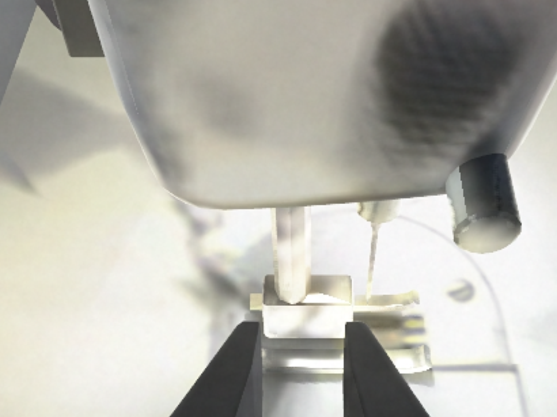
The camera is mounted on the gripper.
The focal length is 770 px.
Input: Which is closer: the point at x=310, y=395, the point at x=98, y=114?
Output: Between the point at x=310, y=395 and the point at x=98, y=114, the one more in the foreground is the point at x=310, y=395.
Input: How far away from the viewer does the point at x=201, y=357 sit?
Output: In camera coordinates, the point at x=201, y=357 has a depth of 0.157 meters.
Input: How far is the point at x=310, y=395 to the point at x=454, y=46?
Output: A string stretched from the point at x=310, y=395 to the point at x=454, y=46 would measure 0.093 meters.
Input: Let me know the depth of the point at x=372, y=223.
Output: The camera sees the point at x=372, y=223 at a depth of 0.131 meters.
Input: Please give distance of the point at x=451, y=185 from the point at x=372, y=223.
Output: The point at x=451, y=185 and the point at x=372, y=223 sit about 0.046 meters from each other.
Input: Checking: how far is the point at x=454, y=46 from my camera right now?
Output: From the viewpoint of this photo, the point at x=454, y=46 is 0.075 meters away.
